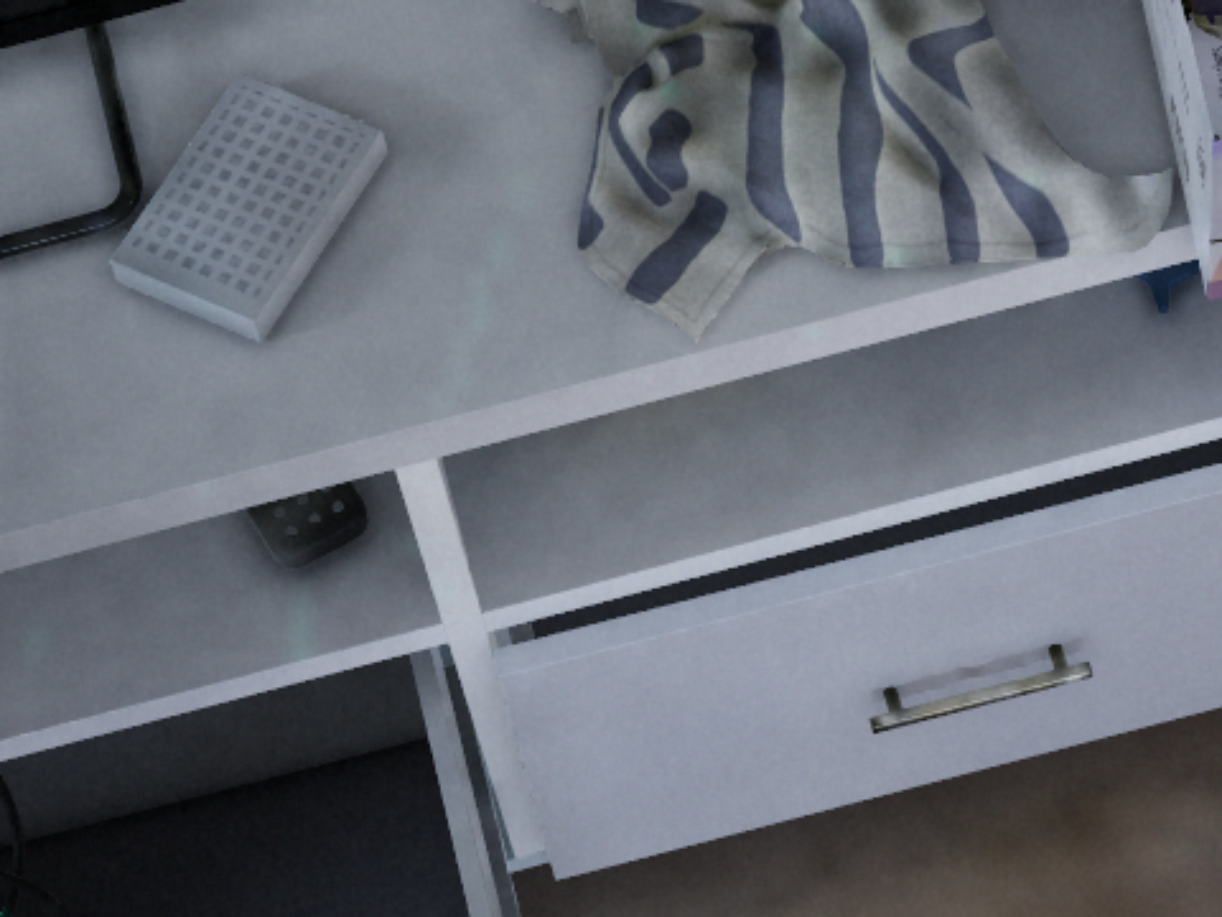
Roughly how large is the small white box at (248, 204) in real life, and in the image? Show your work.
Physical size ~ 12.8 cm
Edges: (180, 308), (316, 104)
Size in the image = sqrt((316 - 180)**2 + (308 - 104)**2) = 245 px
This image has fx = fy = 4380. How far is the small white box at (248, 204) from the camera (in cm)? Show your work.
Depth = focal length * physical size / size in the image = 4380 * 12.8 / 245 = 228.8 cm
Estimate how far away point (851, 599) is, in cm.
235.6
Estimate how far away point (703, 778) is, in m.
2.491
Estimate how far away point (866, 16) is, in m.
2.175
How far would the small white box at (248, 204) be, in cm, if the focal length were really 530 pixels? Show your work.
Depth = focal length * physical size / size in the image = 530 * 12.8 / 245 = 27.7 cm
